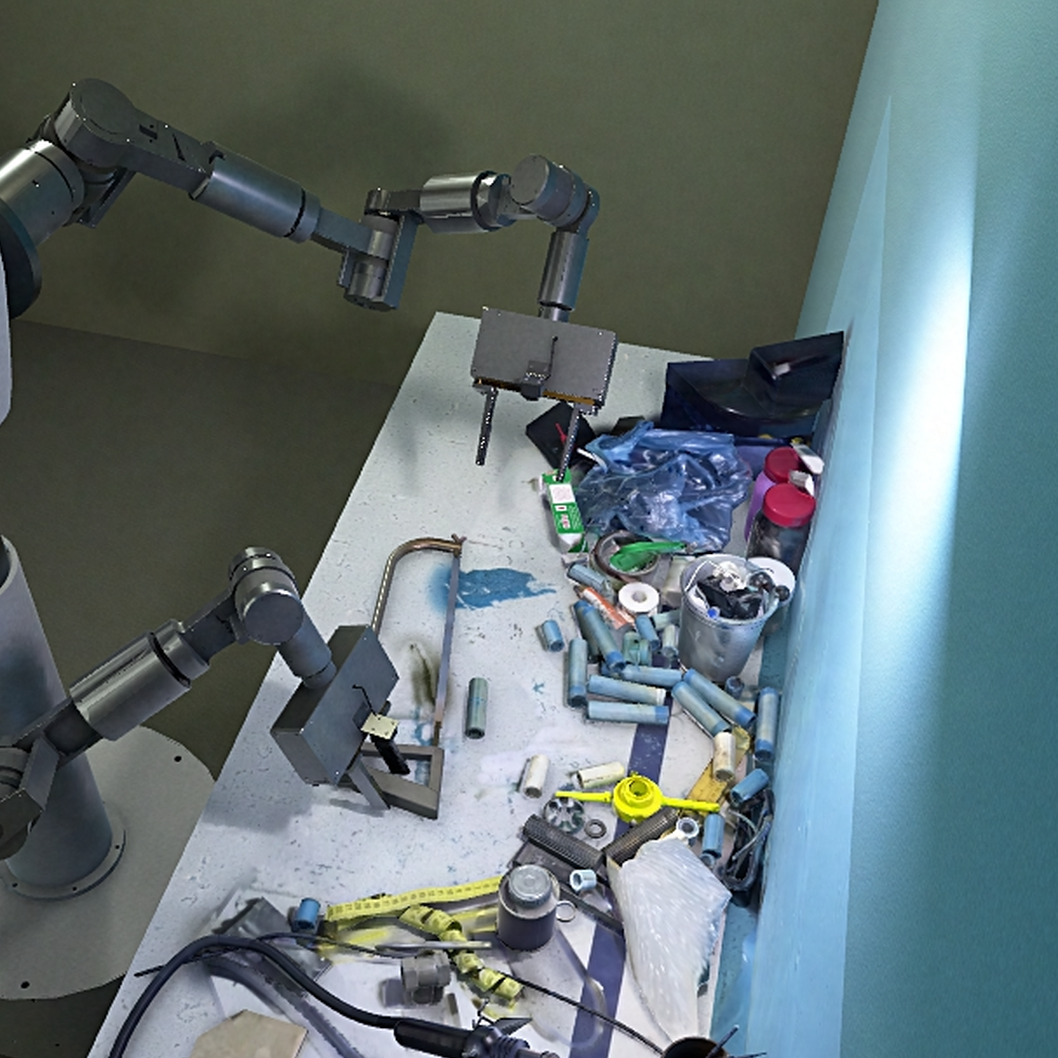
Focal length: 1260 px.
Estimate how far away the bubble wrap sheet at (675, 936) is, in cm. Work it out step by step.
Actual size ≈ 10.3 cm
Edges: (627, 949), (719, 926)
Apparent size = sqrt((719 - 627)^2 + (949 - 926)^2) = 95 px
Distance = focal length * actual size / apparent size = 1260 * 10.3 / 95 = 136.6 cm
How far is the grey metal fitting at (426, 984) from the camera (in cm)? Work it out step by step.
Actual size ≈ 5.3 cm
Edges: (426, 950), (426, 1003)
Apparent size = 1003 - 950 = 53 px
Distance = focal length * actual size / apparent size = 1260 * 5.3 / 53 = 126.0 cm
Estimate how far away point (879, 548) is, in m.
1.066
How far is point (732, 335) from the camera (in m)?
2.887
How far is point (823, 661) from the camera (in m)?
1.277
